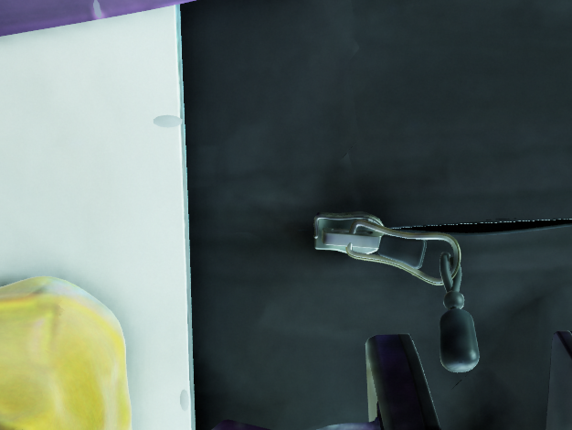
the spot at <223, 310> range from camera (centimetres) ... 21
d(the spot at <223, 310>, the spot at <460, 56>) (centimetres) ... 7
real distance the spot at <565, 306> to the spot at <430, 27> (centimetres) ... 6
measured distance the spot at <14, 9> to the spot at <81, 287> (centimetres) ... 5
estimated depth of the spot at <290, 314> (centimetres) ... 21
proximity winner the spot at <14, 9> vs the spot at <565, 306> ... spot at <14, 9>
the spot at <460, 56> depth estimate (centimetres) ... 20
